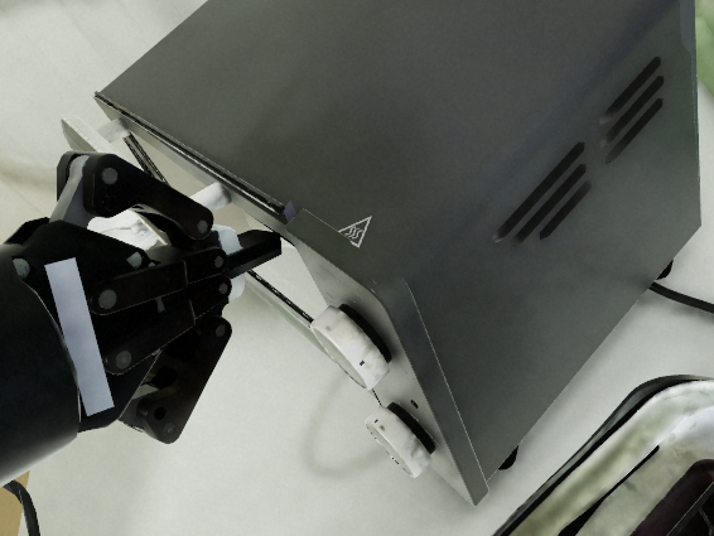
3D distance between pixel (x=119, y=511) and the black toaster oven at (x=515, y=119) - 42.1 cm
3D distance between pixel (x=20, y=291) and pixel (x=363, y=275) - 12.0 cm
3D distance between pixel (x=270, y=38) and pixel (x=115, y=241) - 22.4 cm
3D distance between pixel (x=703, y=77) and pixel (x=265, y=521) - 47.8 cm
